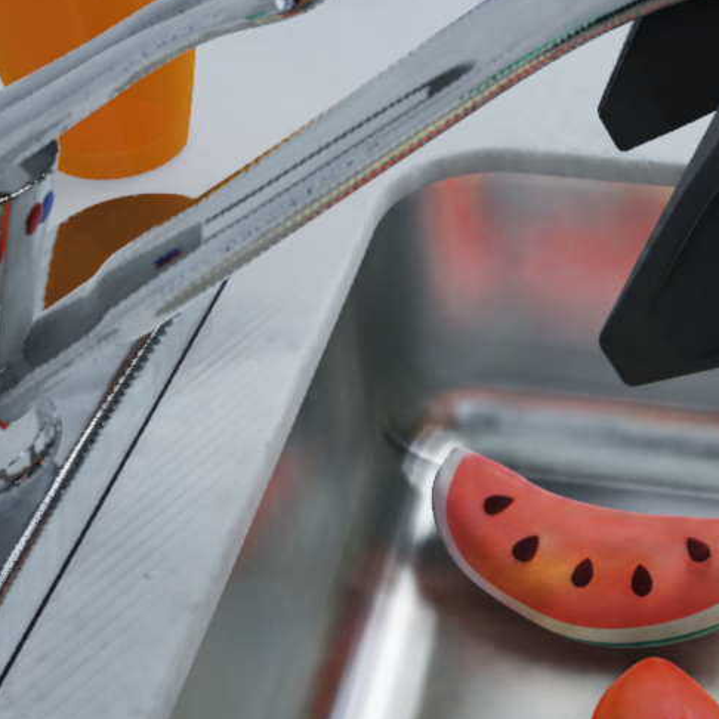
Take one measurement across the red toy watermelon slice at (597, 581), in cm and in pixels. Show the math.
Actual size ≈ 4.8 cm
Edge pixels: (583, 641), (616, 510)
Size in the image = √((616 - 583)² + (641 - 510)²) = 135 px
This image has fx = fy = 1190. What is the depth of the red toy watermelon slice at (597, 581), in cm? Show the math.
Distance = focal length · actual size / size in the image = 1190 · 4.8 / 135 = 42.3 cm
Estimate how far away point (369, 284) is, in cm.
44.2
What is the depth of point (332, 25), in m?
0.507
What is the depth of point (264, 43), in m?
0.493
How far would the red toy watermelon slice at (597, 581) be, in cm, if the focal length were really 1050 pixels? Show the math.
Distance = focal length · actual size / size in the image = 1050 · 4.8 / 135 = 37.3 cm
